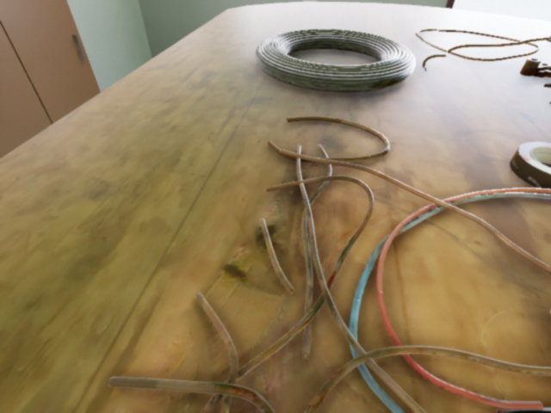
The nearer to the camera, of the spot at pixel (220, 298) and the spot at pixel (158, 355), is the spot at pixel (158, 355).
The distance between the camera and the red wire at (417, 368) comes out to 167 mm.
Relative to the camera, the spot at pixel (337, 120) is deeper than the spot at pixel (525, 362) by 205 mm.
